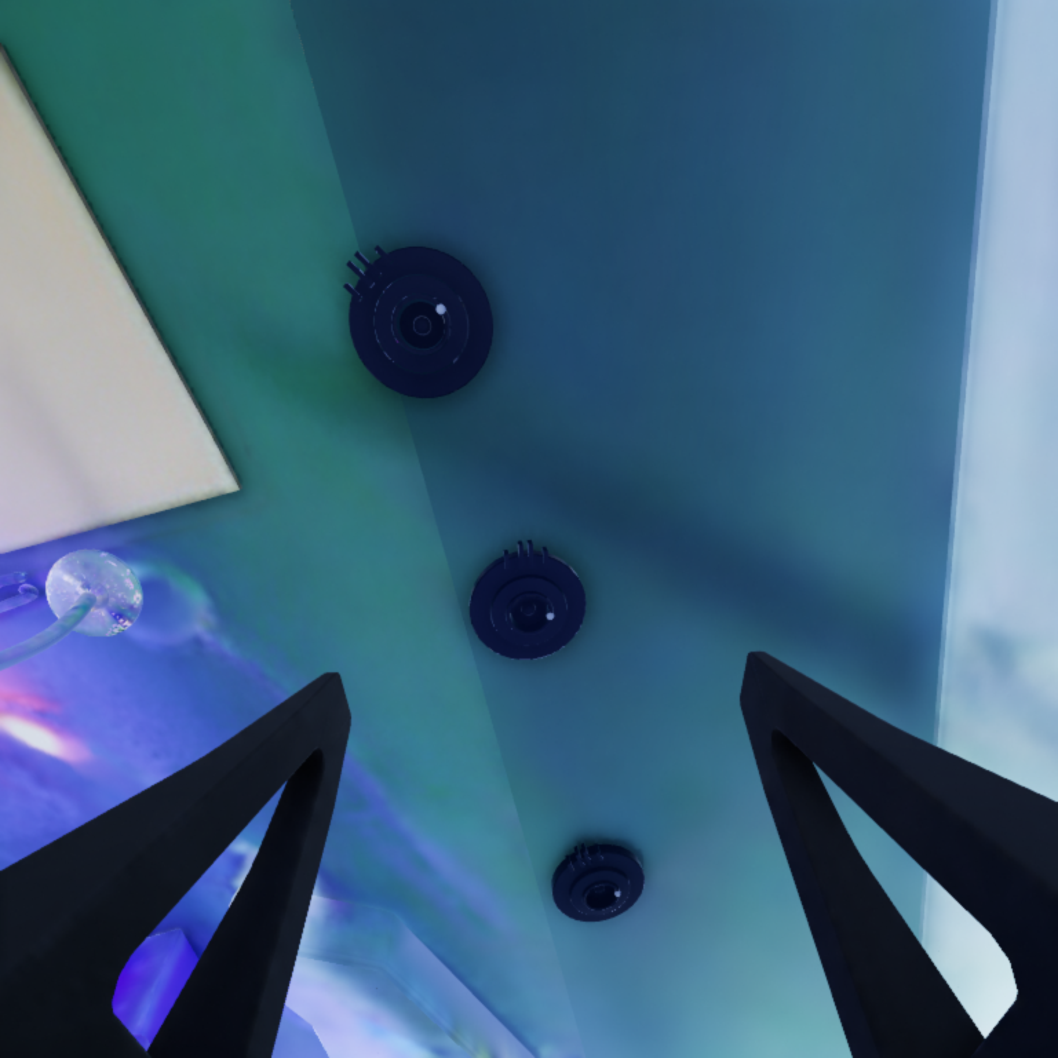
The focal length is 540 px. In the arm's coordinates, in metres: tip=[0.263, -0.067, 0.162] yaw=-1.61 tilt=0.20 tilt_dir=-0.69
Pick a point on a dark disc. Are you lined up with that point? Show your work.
Dark disc: pixel (440, 310)
Where the gripper would land: (499, 505)
Offset right in the picture ≈ -0.018 m
Offset up in the picture ≈ 0.079 m
Picture right, in the arm's axes = (cos(yaw), sin(yaw)) = (cos(-1.61), sin(-1.61)) = (-0.039, -0.999)
Picture up, in the arm's axes = (-sin(yaw), cos(yaw)) = (0.999, -0.039)
Move = offset right · picture right + offset up · picture up = -0.018 · (-0.039, -0.999) + 0.079 · (0.999, -0.039) = (0.080, 0.015) m
Target = tip + move = (0.263, -0.067) + (0.080, 0.015) = (0.343, -0.052) m
Distance to move = √(0.080² + 0.015²) = 0.081 m
Lined up (within 0.02 m)? 0.081 ≥ 0.02, so no
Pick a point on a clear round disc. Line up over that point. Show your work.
Clear round disc: pixel (105, 579)
Where the gripper would land: (499, 505)
Offset right in the picture ≈ -0.159 m
Offset up in the picture ≈ -0.015 m
Picture right, in the arm's axes = (cos(yaw), sin(yaw)) = (cos(-1.61), sin(-1.61)) = (-0.039, -0.999)
Picture up, in the arm's axes = (-sin(yaw), cos(yaw)) = (0.999, -0.039)
Move = offset right · picture right + offset up · picture up = -0.159 · (-0.039, -0.999) + (-0.015) · (0.999, -0.039) = (-0.009, 0.159) m
Target = tip + move = (0.263, -0.067) + (-0.009, 0.159) = (0.254, 0.092) m
Distance to move = √((-0.009)² + 0.159²) = 0.159 m
Lined up to begin with (within 0.02 m)? 0.159 ≥ 0.02, so no
